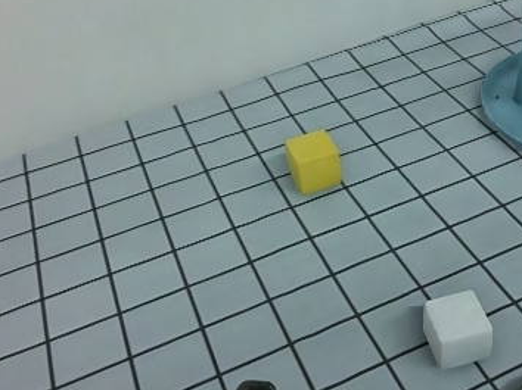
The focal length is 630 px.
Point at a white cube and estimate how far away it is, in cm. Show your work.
Pixel: (450, 328)
Endpoints: (448, 296), (467, 363)
Size in pixels = √((467 − 448)² + (363 − 296)²) = 70 px
Physical size ≈ 4.1 cm
Depth = focal length × physical size ÷ size in pixels = 630 × 4.1 ÷ 70 = 36.9 cm
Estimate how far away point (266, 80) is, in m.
0.64
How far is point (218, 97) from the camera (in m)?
0.62
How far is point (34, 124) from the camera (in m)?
0.57
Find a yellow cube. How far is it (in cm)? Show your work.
Pixel: (313, 153)
Endpoints: (305, 134), (323, 188)
Size in pixels = √((323 − 305)² + (188 − 134)²) = 57 px
Physical size ≈ 4.6 cm
Depth = focal length × physical size ÷ size in pixels = 630 × 4.6 ÷ 57 = 50.8 cm
